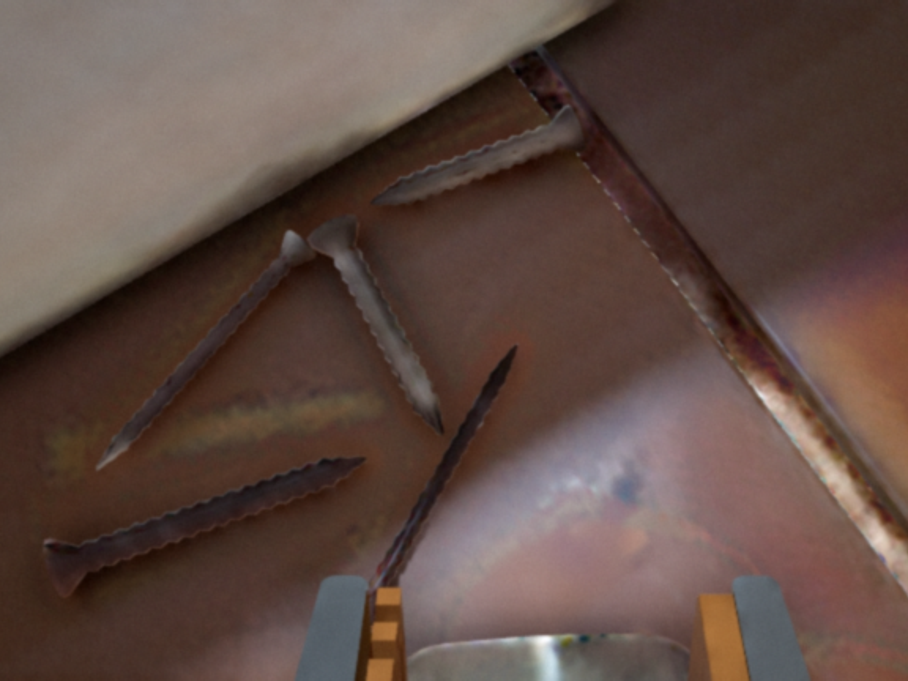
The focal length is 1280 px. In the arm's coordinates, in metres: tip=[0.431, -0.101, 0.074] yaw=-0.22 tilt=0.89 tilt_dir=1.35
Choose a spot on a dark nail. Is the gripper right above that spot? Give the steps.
Dark nail: pixel (453, 451)
Spot straight below the gripper: (545, 656)
Gap right in the picture ~ -0.010 m
Gap up in the picture ~ 0.023 m
Picture right, in the arm's axes = (cos(yaw), sin(yaw)) = (cos(-0.22), sin(-0.22)) = (0.976, -0.218)
Picture up, in the arm's axes = (-sin(yaw), cos(yaw)) = (0.218, 0.976)
Move = gap right * picture right + gap up * picture up = -0.010 * (0.976, -0.218) + 0.023 * (0.218, 0.976) = (-0.005, 0.025) m
Goal = tip + move = (0.431, -0.101) + (-0.005, 0.025) = (0.426, -0.076) m
Length of the move = sqrt((-0.005)**2 + 0.025**2) = 0.025 m
Lined up (within 0.02 m)? 0.025 >= 0.02, so no
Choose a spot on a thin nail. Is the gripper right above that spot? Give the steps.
Thin nail: pixel (292, 251)
Spot straight below the gripper: (545, 656)
Gap right in the picture ~ -0.029 m
Gap up in the picture ~ 0.047 m
Picture right, in the arm's axes = (cos(yaw), sin(yaw)) = (cos(-0.22), sin(-0.22)) = (0.976, -0.218)
Picture up, in the arm's axes = (-sin(yaw), cos(yaw)) = (0.218, 0.976)
Move = gap right * picture right + gap up * picture up = -0.029 * (0.976, -0.218) + 0.047 * (0.218, 0.976) = (-0.018, 0.052) m
Goal = tip + move = (0.431, -0.101) + (-0.018, 0.052) = (0.413, -0.049) m
Length of the move = sqrt((-0.018)**2 + 0.052**2) = 0.055 m
Lined up (within 0.02 m)? 0.055 >= 0.02, so no
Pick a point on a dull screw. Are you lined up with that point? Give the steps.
Dull screw: pixel (543, 136)
Spot straight below the gripper: (545, 656)
Gap right in the picture ~ 0.000 m
Gap up in the picture ~ 0.061 m
Picture right, in the arm's axes = (cos(yaw), sin(yaw)) = (cos(-0.22), sin(-0.22)) = (0.976, -0.218)
Picture up, in the arm's axes = (-sin(yaw), cos(yaw)) = (0.218, 0.976)
Move = gap right * picture right + gap up * picture up = 0.000 * (0.976, -0.218) + 0.061 * (0.218, 0.976) = (0.013, 0.060) m
Goal = tip + move = (0.431, -0.101) + (0.013, 0.060) = (0.444, -0.041) m
Length of the move = sqrt(0.013**2 + 0.060**2) = 0.061 m
Lined up (within 0.02 m)? 0.061 >= 0.02, so no
